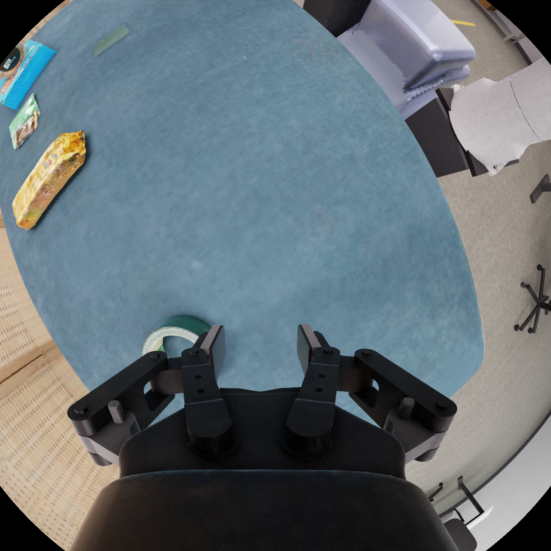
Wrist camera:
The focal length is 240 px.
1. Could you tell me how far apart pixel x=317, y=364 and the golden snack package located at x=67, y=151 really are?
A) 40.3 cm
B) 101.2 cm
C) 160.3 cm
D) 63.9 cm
A
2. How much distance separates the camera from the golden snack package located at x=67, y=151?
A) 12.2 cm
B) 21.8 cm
B
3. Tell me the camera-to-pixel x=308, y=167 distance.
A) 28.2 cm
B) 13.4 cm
A
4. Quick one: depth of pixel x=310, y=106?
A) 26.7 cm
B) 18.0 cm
A
